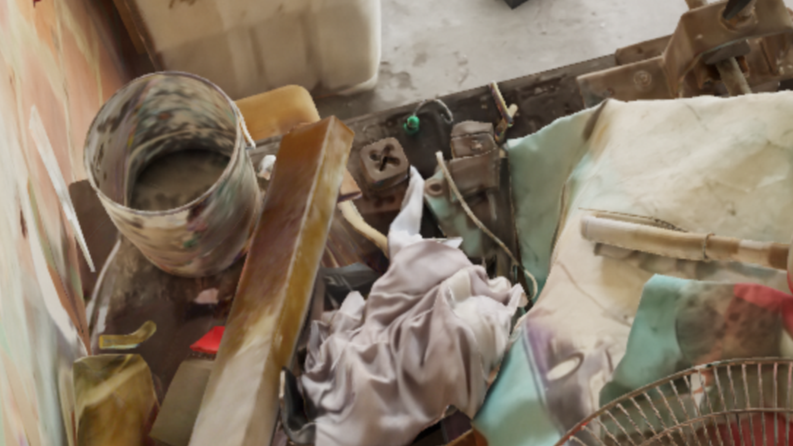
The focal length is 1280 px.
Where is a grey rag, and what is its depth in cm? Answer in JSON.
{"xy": [392, 380], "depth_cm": 112.4}
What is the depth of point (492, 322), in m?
1.13
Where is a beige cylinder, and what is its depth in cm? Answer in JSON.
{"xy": [701, 243], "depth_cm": 105.9}
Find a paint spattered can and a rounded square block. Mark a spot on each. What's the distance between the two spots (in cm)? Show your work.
Paint spattered can: pixel (152, 170), depth ≈ 141.8 cm
Rounded square block: pixel (371, 160), depth ≈ 138.6 cm
Gap in the image plane ≈ 24.3 cm
Depth gap = 141.8 − 138.6 = 3.2 cm
Distance = √(gap in the image plane² + depth gap²) = √(24.3² + 3.2²) = 24.5 cm
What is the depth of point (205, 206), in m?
1.24
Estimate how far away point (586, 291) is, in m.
1.12
